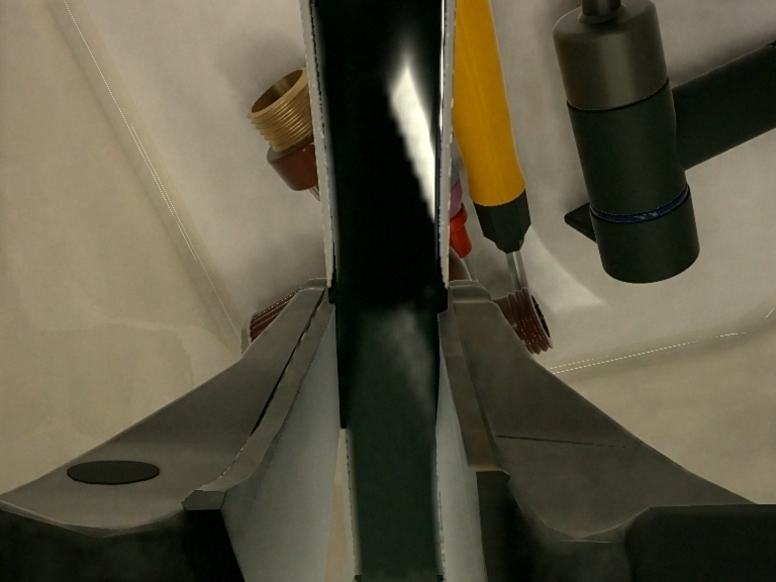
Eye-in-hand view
Along the tool's pointing axis, how far past the tip is the black faucet at pixel (597,37)? (Unit: mm)
71 mm
Is the black faucet at pixel (597,37) right of the gripper or left of it?
Right
